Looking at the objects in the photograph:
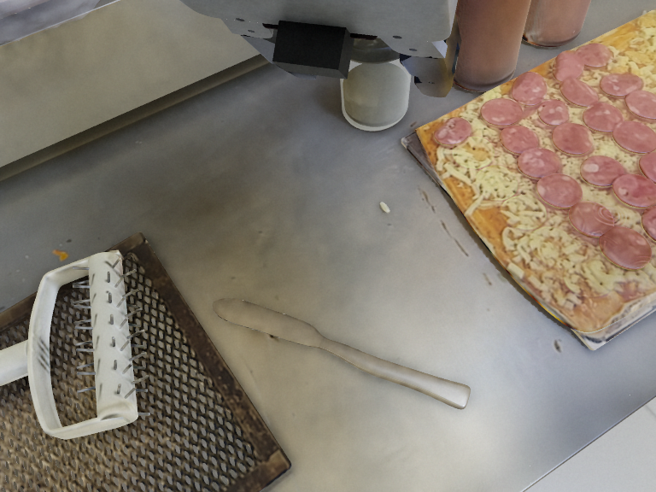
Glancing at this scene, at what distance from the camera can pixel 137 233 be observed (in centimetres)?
44.4

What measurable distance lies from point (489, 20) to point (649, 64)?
7.17 inches

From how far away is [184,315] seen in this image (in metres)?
0.400

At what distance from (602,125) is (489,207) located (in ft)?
0.456

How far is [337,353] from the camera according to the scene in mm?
374

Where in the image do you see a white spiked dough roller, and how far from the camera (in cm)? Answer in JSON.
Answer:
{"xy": [114, 302], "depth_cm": 37.3}

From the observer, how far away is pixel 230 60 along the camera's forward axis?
0.500 metres

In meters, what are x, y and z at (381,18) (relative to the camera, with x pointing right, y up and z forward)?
(0.027, 0.115, 0.252)

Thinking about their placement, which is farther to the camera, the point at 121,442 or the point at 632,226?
the point at 632,226

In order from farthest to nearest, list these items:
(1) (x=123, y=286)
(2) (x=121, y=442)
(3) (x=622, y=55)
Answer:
(3) (x=622, y=55)
(1) (x=123, y=286)
(2) (x=121, y=442)

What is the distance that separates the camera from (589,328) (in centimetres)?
36.2

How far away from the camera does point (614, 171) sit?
42.4 cm

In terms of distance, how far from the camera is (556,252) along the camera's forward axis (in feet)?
1.289

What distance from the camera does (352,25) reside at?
0.891 ft

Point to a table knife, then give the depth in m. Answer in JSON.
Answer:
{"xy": [272, 327], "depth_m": 0.390}

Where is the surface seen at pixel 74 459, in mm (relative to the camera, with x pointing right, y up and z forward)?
(-176, -149, 348)

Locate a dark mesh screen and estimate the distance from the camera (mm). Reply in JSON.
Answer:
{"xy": [182, 315], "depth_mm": 400}

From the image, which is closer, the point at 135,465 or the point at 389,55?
the point at 135,465

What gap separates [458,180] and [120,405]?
31.8 centimetres

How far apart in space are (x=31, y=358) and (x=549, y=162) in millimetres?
437

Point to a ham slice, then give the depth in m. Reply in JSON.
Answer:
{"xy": [538, 167], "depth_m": 0.432}
